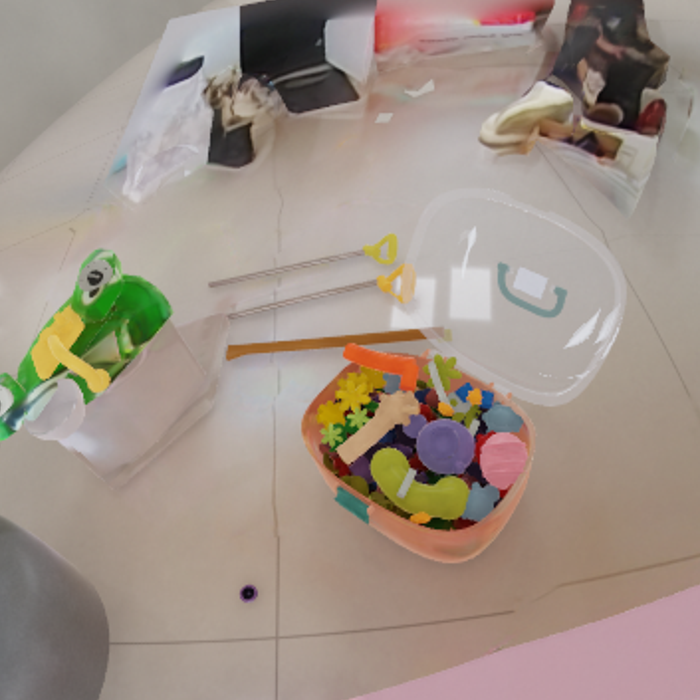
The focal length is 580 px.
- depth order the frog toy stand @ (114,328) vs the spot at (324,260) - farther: The spot at (324,260).
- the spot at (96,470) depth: 41.7 inches.
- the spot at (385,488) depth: 32.2 inches.
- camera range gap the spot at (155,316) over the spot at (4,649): 16.3 inches.
